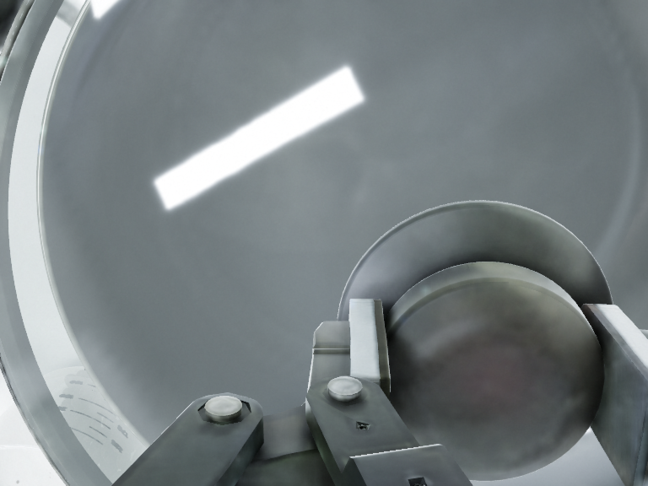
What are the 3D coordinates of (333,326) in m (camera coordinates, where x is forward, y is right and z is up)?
(0.154, 0.002, -0.017)

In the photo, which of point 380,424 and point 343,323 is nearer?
point 380,424

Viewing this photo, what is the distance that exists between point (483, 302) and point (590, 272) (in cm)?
3.4

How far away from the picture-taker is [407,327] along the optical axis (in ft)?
0.476

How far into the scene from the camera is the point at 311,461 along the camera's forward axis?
0.114 meters

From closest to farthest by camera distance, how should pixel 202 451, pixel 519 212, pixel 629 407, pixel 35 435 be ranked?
pixel 202 451 → pixel 629 407 → pixel 519 212 → pixel 35 435

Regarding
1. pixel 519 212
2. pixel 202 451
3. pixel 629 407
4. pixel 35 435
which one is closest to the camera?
pixel 202 451

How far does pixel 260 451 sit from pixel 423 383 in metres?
0.043

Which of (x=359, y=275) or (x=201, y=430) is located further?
(x=359, y=275)

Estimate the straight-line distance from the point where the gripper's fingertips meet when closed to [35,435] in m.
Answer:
0.123

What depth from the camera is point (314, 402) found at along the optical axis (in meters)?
0.117

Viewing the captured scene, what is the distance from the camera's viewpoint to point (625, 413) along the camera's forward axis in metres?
0.137

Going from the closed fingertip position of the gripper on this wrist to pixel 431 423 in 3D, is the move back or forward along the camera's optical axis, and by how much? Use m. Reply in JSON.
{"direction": "back", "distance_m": 0.018}

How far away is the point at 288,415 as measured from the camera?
4.82 inches

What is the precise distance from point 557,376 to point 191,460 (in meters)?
0.074

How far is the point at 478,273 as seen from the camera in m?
0.145

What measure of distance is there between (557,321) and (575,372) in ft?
0.035

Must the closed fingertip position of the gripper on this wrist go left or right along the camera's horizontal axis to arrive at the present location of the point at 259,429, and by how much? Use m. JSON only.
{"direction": "left", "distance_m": 0.042}

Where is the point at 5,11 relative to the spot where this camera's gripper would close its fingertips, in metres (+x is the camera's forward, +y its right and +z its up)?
(0.062, -0.127, 0.090)

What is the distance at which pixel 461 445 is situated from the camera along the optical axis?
0.149 metres

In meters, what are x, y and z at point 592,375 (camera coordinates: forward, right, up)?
(0.146, 0.051, -0.025)

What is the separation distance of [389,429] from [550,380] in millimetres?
47

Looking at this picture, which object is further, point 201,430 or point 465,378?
point 465,378

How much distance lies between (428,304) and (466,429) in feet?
0.085

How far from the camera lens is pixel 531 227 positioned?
160mm

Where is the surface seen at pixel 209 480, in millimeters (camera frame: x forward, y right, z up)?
(98, -15, -30)

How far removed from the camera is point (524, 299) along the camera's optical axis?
5.57 inches
